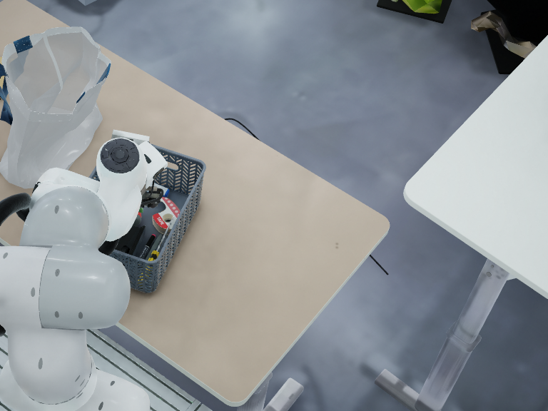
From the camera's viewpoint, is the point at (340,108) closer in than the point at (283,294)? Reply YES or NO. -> NO
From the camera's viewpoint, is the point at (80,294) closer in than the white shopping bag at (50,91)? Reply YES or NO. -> YES
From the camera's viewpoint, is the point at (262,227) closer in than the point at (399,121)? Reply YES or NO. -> YES
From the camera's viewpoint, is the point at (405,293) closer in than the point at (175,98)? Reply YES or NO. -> NO
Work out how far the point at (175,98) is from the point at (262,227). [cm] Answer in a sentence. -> My estimate is 44 centimeters.
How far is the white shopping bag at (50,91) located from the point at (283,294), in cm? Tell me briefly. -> Roughly 73 centimeters.
